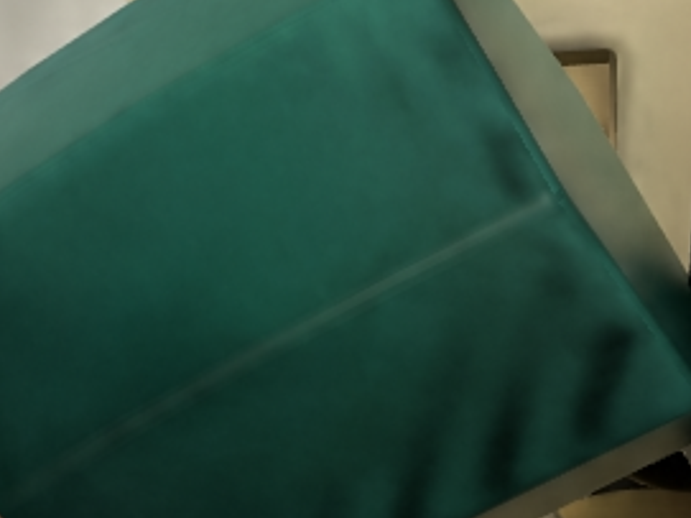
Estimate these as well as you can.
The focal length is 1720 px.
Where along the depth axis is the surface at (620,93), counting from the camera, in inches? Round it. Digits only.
8
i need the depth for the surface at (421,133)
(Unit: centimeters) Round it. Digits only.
10
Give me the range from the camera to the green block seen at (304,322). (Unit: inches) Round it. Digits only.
4
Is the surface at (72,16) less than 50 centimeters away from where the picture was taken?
yes
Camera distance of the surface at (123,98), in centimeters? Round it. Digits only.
11
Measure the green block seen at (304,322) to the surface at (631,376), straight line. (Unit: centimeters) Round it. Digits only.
2
